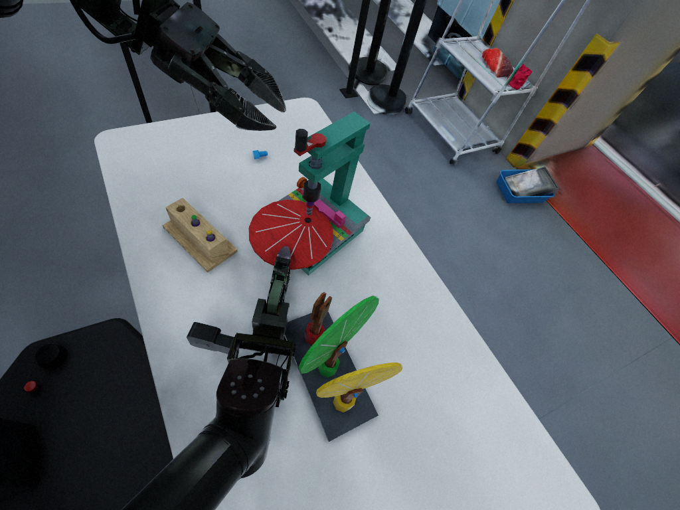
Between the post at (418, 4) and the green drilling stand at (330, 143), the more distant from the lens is the post.
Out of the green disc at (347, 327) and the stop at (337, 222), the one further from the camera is the stop.
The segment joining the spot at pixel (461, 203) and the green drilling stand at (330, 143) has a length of 166 centimetres.
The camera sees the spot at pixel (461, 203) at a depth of 208 centimetres.
